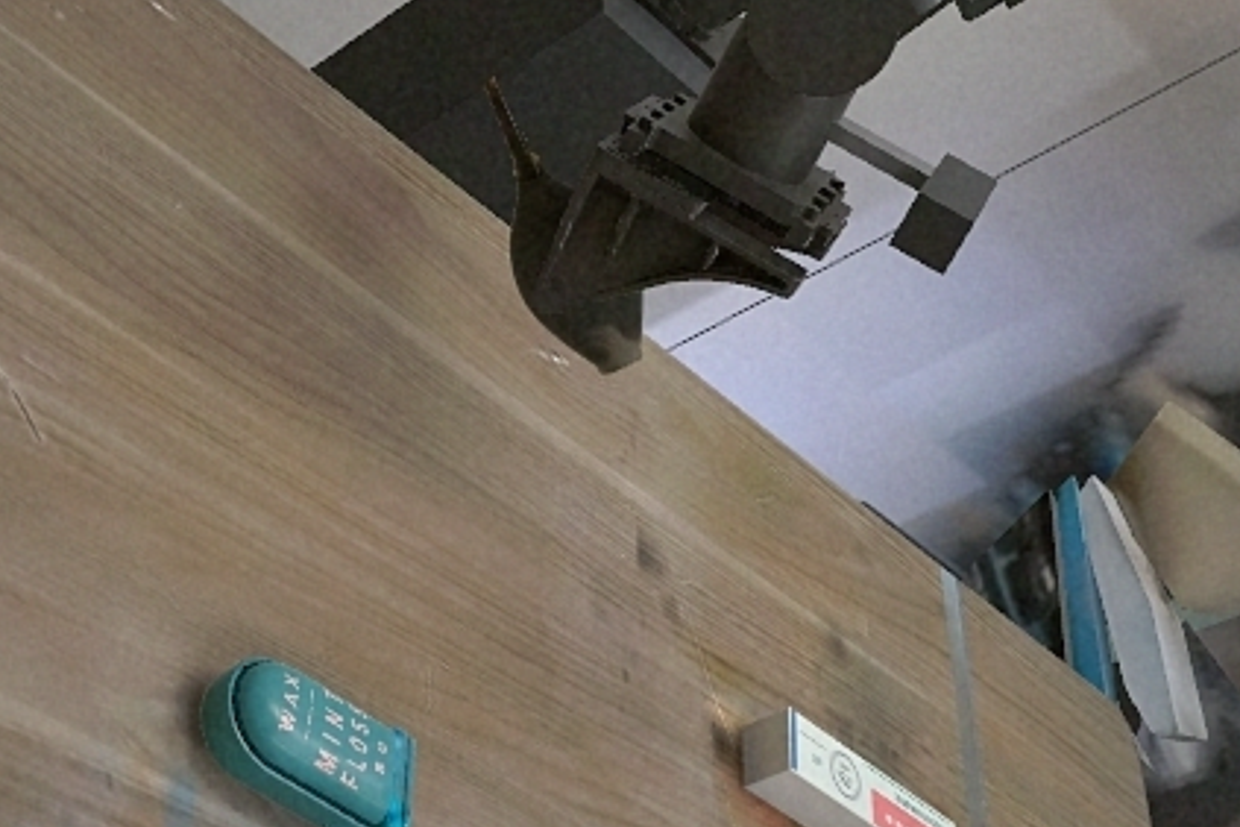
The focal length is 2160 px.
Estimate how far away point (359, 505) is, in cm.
92.1
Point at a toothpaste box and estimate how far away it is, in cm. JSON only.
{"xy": [822, 802], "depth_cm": 105.5}
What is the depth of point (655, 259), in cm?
91.1
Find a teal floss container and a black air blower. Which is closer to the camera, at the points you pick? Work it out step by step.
Teal floss container: at (244, 722), depth ~ 77.9 cm
Black air blower: at (532, 250), depth ~ 93.4 cm
Depths: 77.9 < 93.4
Closer to the camera: teal floss container
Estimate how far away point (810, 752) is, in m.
1.054
